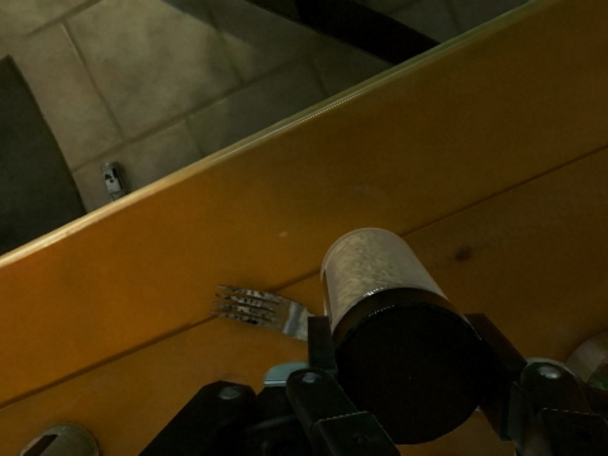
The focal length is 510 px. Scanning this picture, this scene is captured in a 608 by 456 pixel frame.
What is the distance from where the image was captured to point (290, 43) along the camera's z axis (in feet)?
3.697

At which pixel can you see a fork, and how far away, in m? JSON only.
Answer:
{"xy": [295, 321], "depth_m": 0.304}

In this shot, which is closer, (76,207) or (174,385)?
(174,385)

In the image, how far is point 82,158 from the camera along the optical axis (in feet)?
3.979

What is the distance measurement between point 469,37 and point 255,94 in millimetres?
927

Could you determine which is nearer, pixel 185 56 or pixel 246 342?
pixel 246 342

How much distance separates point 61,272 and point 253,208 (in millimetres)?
127

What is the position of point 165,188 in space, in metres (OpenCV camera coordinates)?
(-0.081, -0.023, 0.298)

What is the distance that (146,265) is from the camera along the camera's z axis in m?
0.308

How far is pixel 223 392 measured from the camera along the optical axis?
0.114 m

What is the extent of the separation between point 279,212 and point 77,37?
1.087 meters

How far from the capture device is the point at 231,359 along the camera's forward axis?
0.315 m

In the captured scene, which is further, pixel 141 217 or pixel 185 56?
pixel 185 56

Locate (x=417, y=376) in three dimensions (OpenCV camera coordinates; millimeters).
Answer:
(32, 42, 143)

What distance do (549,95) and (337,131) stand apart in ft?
0.375

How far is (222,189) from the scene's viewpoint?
295 mm

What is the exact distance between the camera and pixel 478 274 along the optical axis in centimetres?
29.3

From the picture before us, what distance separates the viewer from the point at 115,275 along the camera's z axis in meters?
0.310
